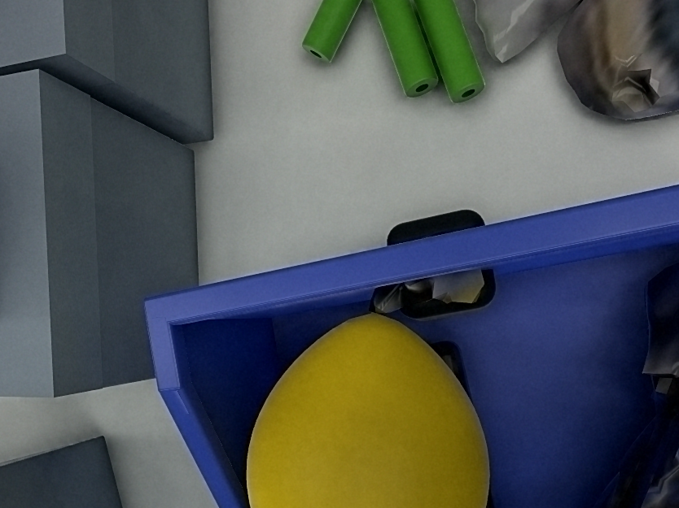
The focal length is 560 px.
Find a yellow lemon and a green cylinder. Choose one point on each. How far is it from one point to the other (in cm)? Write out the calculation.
Yellow lemon: pixel (412, 484), depth ~ 13.1 cm
Green cylinder: pixel (409, 45), depth ~ 19.4 cm
Difference across the image ~ 13.5 cm
Depth difference = 19.4 - 13.1 = 6.3 cm
Total distance = sqrt(difference across the image**2 + depth difference**2) = sqrt(13.5**2 + 6.3**2) = 14.9 cm
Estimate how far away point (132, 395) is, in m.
0.247
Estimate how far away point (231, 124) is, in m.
0.228
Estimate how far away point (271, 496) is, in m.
0.140
